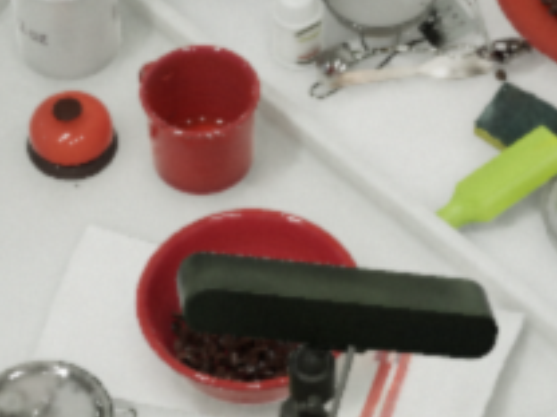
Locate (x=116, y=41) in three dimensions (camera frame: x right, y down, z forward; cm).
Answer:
(-12.7, -13.1, 256.5)

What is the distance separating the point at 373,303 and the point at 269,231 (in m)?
0.706

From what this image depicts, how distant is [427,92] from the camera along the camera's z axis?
2.551 metres

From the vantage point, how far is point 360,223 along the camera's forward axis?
2465 mm

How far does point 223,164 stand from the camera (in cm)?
245.7

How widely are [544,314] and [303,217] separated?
0.210 meters

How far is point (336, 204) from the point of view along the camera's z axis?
2477 millimetres

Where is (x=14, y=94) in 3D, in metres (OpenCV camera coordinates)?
(-0.206, -0.089, 2.554)

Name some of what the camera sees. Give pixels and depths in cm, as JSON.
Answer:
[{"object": "red mug", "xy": [215, 116], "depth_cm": 252.8}, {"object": "small steel bowl", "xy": [360, 9], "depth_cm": 259.5}]

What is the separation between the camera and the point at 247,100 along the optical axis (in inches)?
97.81

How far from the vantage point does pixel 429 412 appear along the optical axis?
92.08 inches

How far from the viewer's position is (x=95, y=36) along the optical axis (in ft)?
8.304

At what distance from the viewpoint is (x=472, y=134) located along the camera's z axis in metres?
2.523
